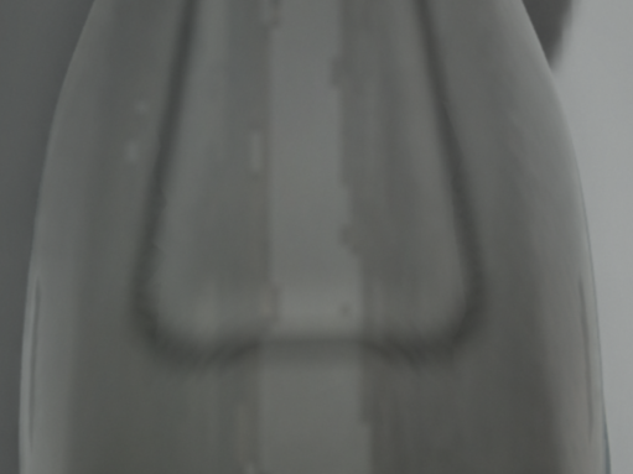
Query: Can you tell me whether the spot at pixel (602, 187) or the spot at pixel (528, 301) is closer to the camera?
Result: The spot at pixel (528, 301).
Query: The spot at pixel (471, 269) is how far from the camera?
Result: 4.3 cm.
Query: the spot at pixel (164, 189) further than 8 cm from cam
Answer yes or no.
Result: No.
